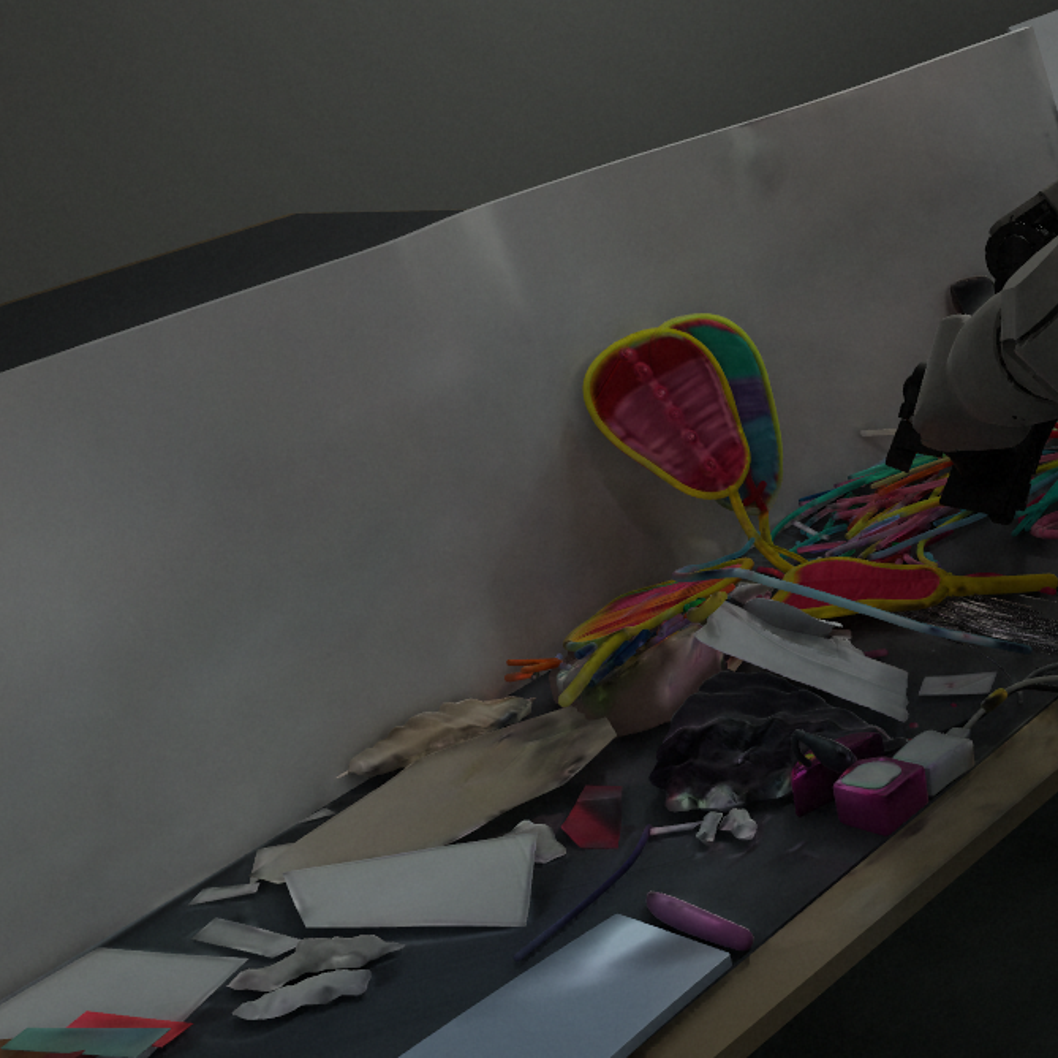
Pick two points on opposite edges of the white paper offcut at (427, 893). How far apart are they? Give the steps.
Physical span ≈ 17.2 cm
Edges: (299, 912), (532, 878)
Span in the image = √((532 − 299)² + (912 − 878)²) = 235 px
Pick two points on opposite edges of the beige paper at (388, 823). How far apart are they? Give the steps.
Physical span ≈ 29.2 cm
Edges: (271, 882), (596, 719)
Span in the image = √((596 − 271)² + (882 − 719)²) = 364 px
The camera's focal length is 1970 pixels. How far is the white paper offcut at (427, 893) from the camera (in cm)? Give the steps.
Depth = focal length × physical span ÷ span in the image = 1970 × 17.2 ÷ 235 = 144.2 cm
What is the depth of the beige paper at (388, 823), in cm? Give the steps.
Depth = focal length × physical span ÷ span in the image = 1970 × 29.2 ÷ 364 = 158.0 cm
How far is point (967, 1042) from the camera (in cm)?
242.0
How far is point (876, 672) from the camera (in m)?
1.625
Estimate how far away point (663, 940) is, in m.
1.311
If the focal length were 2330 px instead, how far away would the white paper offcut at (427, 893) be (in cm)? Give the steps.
Depth = focal length × physical span ÷ span in the image = 2330 × 17.2 ÷ 235 = 170.5 cm
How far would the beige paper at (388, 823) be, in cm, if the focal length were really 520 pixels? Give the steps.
Depth = focal length × physical span ÷ span in the image = 520 × 29.2 ÷ 364 = 41.7 cm
